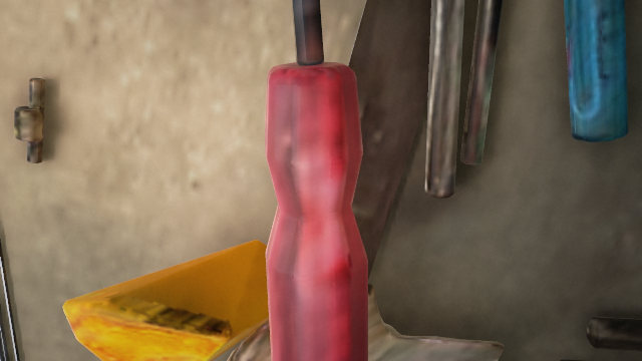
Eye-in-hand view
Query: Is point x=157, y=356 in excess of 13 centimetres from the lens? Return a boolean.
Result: True
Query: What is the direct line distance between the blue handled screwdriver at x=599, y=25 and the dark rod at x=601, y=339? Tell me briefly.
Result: approx 15.0 centimetres
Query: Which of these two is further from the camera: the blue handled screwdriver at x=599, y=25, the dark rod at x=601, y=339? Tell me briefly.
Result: That would be the dark rod.
